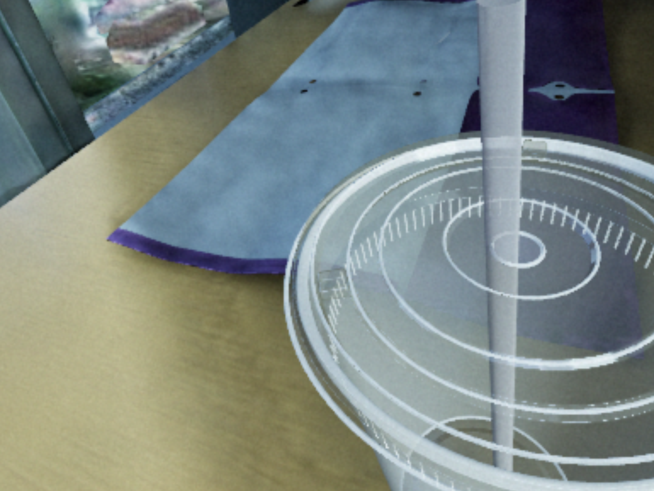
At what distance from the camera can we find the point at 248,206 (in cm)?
32.8

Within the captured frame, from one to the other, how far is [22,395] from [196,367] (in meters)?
0.09

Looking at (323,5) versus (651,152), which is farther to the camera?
(323,5)

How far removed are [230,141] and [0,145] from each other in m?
0.24

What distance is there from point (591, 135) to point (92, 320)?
33.4cm

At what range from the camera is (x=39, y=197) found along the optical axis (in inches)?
14.77

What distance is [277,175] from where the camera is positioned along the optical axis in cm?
35.1

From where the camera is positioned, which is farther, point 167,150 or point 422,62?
point 422,62

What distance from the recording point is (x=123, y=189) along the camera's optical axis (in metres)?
0.37

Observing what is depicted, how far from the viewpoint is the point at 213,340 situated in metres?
0.25

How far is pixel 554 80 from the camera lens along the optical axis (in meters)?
0.39

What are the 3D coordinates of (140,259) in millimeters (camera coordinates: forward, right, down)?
(305, -117, 7)

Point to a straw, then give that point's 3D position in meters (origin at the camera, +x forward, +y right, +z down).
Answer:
(493, 39), at (0.067, 0.023, -0.029)

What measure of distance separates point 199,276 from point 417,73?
0.28 metres

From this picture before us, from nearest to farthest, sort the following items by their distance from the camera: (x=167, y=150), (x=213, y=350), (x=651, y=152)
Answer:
1. (x=213, y=350)
2. (x=651, y=152)
3. (x=167, y=150)

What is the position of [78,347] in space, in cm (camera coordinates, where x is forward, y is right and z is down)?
(26.0, -13.1, 5.2)

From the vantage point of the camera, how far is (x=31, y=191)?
38.5 cm

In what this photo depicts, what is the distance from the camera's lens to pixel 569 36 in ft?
1.46
